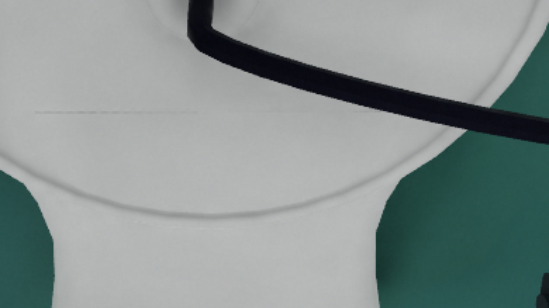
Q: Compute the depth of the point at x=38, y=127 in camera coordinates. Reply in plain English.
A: 9.6 centimeters, roughly.
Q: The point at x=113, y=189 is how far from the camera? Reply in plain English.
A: Close to 10.5 centimeters.
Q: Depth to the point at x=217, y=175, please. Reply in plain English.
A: 10.5 centimeters from the camera.
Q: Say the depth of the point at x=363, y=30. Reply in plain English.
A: I'd say 8.9 centimeters.
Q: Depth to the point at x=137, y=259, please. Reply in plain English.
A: Close to 11.7 centimeters.
